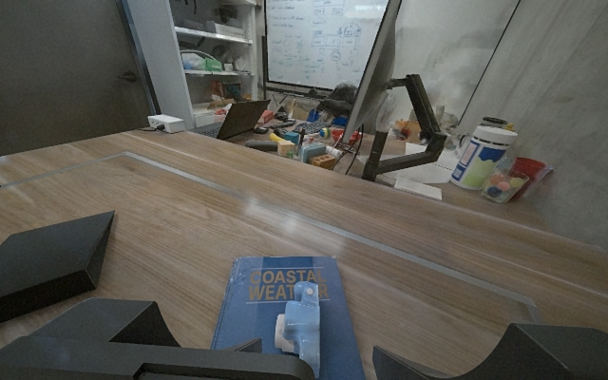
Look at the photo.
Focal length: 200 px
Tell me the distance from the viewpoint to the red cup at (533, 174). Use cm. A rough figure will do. 65 cm
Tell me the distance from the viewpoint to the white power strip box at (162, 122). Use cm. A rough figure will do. 81 cm
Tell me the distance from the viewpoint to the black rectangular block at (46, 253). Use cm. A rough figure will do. 29 cm
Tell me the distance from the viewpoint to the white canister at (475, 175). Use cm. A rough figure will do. 71 cm
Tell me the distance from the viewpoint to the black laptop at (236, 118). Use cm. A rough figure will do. 92 cm
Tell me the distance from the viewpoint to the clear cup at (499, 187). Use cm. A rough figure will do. 66 cm
